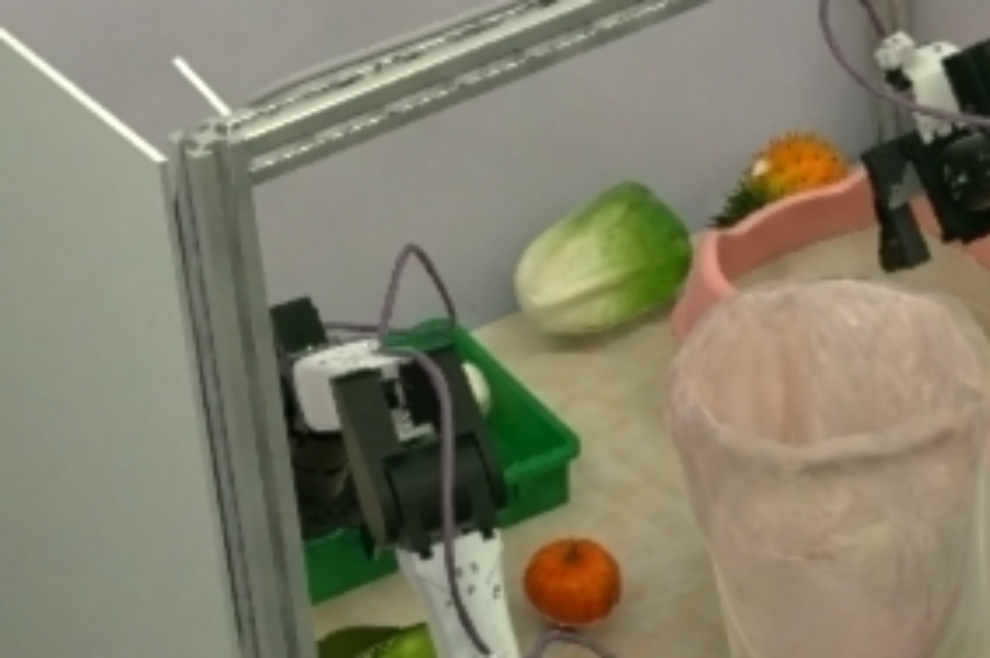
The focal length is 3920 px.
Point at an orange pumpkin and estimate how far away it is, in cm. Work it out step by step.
Pixel: (568, 568)
Endpoints: (521, 581), (622, 581)
Span in pixels = 622 − 521 = 101 px
True span ≈ 8.1 cm
Depth = focal length × true span ÷ span in pixels = 3920 × 8.1 ÷ 101 = 314.4 cm
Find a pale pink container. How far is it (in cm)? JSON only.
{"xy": [792, 495], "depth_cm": 282.5}
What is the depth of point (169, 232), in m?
2.014
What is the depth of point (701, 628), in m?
3.116
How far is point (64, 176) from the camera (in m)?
2.117
